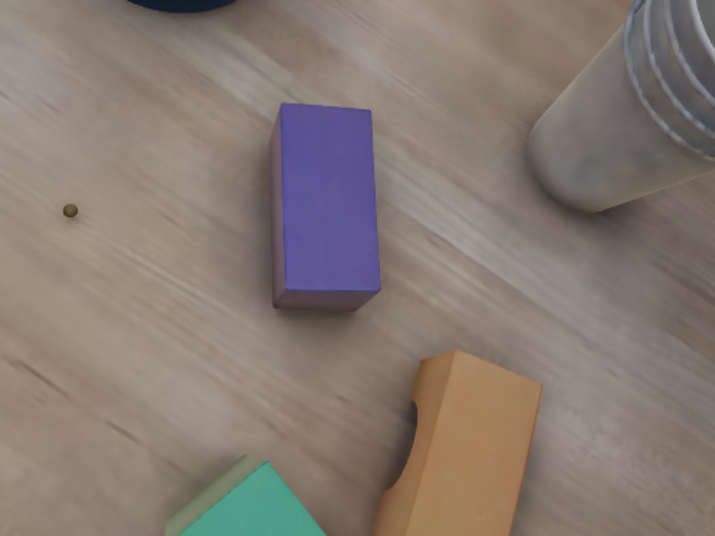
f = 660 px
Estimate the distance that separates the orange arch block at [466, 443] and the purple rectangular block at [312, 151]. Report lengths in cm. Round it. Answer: 12
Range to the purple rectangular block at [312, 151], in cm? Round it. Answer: 26
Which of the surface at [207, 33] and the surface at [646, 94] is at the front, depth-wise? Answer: surface at [646, 94]
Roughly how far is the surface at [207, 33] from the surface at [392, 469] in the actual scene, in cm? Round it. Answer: 21
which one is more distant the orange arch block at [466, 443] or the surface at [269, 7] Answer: surface at [269, 7]
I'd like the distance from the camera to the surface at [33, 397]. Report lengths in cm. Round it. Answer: 24
